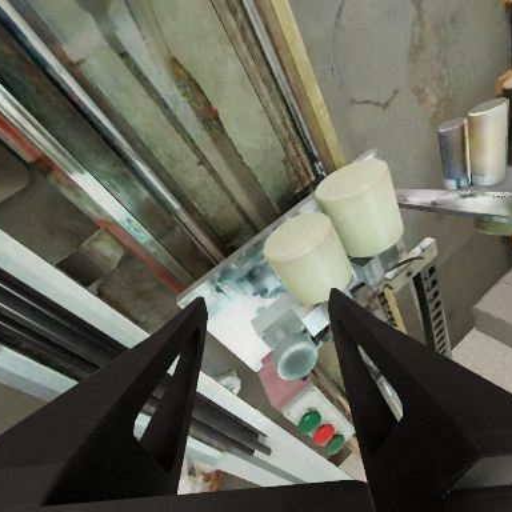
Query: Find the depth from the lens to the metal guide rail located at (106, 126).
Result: The depth is 0.261 metres.
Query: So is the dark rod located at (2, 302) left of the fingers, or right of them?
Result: The dark rod located at (2, 302)? left.
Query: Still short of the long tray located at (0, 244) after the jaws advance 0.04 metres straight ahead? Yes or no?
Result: yes
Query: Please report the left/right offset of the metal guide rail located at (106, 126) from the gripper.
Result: That's 0.180 metres to the left.
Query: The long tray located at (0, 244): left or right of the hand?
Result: The answer is left.
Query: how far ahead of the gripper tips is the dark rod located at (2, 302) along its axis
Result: 0.096 metres ahead.
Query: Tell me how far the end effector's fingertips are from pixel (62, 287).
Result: The gap is 0.214 metres.
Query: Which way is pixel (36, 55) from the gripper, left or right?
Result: Left, that's it.
